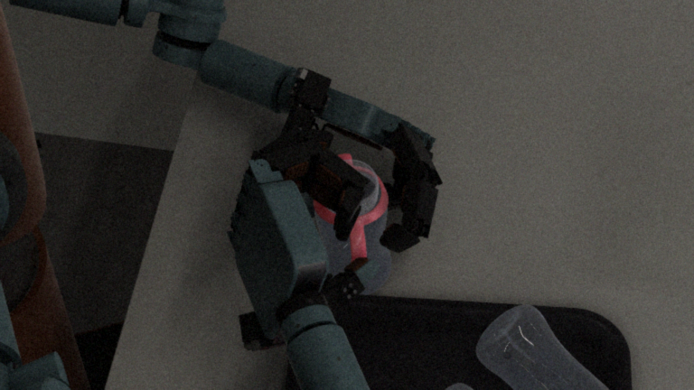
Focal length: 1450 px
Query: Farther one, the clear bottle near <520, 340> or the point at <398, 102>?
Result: Between the clear bottle near <520, 340> and the point at <398, 102>, the object deeper in the scene is the point at <398, 102>.
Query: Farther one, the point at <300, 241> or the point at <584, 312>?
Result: Between the point at <300, 241> and the point at <584, 312>, the object deeper in the scene is the point at <584, 312>.
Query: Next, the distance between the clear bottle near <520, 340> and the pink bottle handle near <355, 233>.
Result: Measured point to point, the clear bottle near <520, 340> and the pink bottle handle near <355, 233> are 0.17 metres apart.
